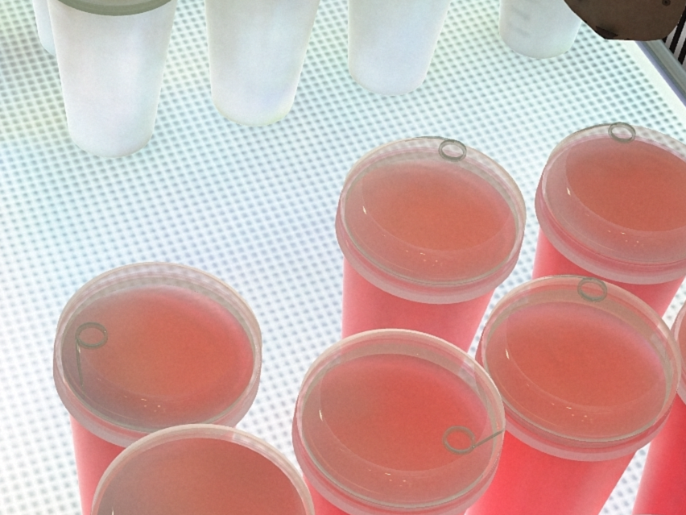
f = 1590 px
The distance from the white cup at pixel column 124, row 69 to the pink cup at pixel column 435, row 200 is 280 mm.
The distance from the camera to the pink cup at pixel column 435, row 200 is 754 mm.
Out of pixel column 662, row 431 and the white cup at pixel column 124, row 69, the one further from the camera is the white cup at pixel column 124, row 69.
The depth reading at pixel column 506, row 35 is 1123 mm.
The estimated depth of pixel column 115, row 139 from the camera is 1007 mm.
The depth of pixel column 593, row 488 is 731 mm.
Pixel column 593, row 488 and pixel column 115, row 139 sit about 420 mm from each other.
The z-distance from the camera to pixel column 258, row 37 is 982 mm.
